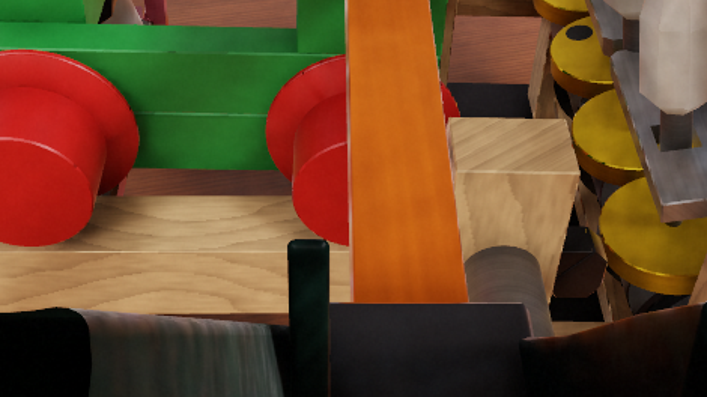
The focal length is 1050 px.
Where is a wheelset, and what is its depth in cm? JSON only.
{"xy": [23, 190], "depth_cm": 16.8}
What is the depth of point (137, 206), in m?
0.18
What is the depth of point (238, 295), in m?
0.18
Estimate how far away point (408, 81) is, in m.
0.11
